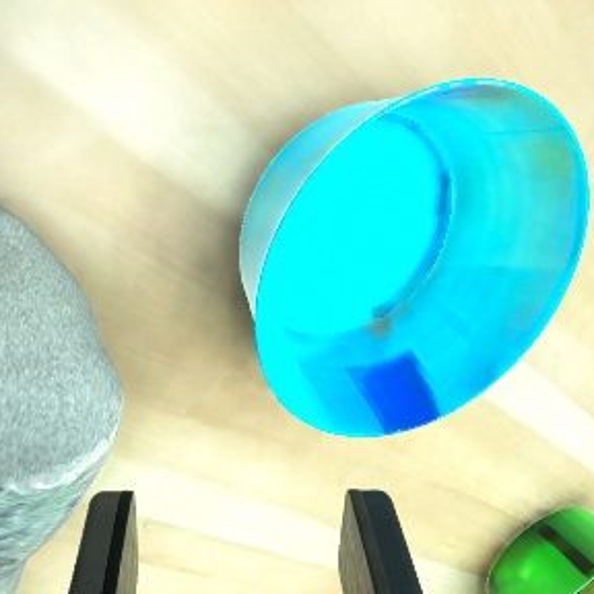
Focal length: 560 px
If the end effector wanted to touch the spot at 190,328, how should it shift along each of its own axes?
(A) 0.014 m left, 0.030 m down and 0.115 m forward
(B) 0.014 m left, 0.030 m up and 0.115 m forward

(A) 0.014 m left, 0.030 m down and 0.115 m forward

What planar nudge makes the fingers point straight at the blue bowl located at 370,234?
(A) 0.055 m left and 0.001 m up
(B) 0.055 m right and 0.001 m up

(B) 0.055 m right and 0.001 m up

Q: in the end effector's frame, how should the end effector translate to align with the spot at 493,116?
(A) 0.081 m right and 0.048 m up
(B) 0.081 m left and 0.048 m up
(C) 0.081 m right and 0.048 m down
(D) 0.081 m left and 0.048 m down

(A) 0.081 m right and 0.048 m up

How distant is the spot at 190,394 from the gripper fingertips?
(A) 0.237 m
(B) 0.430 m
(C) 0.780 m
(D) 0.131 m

(D) 0.131 m

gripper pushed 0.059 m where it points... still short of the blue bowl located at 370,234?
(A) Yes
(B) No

(A) Yes

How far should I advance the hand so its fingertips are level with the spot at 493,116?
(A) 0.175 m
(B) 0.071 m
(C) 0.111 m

(C) 0.111 m

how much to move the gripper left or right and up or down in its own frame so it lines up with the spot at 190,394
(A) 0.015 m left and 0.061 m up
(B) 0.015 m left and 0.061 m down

(B) 0.015 m left and 0.061 m down

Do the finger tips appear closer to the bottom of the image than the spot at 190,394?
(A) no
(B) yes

(B) yes

